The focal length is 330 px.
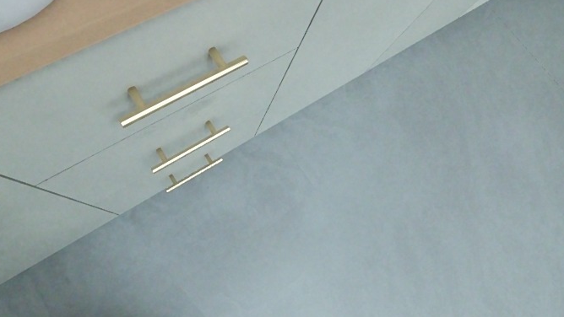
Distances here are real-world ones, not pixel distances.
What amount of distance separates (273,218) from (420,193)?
47.8 centimetres

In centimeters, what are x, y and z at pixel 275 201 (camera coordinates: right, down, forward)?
(-2.6, 12.9, 99.1)

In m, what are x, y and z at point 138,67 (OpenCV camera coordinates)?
(-0.134, -0.084, 0.289)

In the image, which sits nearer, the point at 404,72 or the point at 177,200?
the point at 177,200

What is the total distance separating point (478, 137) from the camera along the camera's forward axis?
121.2 cm

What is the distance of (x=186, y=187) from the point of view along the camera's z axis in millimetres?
937

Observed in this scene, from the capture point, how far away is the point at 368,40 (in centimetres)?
72.5

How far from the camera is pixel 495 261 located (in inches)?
43.64

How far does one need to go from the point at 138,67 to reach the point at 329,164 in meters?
0.826

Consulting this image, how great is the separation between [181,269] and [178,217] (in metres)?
0.140

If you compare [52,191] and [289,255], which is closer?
[52,191]

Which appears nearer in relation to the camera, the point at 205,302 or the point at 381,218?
the point at 205,302

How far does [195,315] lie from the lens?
0.863m

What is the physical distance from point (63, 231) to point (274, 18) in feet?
1.894

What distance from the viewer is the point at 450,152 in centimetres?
117.2

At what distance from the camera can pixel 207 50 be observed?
33.9cm

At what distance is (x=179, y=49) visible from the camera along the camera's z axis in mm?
305
